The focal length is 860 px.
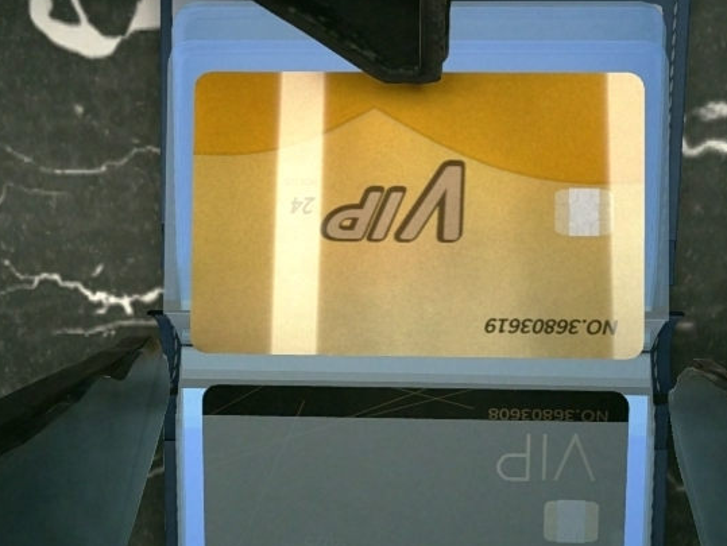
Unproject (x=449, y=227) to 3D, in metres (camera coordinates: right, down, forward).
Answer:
(0.016, -0.009, 0.162)

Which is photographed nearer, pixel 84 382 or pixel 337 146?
pixel 84 382

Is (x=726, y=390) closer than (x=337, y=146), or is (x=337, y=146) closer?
(x=726, y=390)

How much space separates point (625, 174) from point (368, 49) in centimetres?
5.4

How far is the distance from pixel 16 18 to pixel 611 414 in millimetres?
145

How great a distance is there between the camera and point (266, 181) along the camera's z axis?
0.538 feet

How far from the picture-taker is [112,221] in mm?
182

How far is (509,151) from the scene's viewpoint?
0.161 meters

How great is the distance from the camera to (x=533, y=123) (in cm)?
16.0

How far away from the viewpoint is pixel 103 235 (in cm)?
18.3

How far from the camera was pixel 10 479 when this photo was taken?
0.099 meters

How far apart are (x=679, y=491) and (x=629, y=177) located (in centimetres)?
7.0

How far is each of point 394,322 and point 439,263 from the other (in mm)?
14

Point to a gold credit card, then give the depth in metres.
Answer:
(387, 239), 0.163 metres

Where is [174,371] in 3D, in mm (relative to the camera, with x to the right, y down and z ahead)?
(-39, 20, 182)

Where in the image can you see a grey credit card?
(475, 401)

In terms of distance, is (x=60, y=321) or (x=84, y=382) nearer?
(x=84, y=382)

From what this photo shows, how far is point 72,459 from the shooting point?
115mm

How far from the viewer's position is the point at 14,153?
0.182m
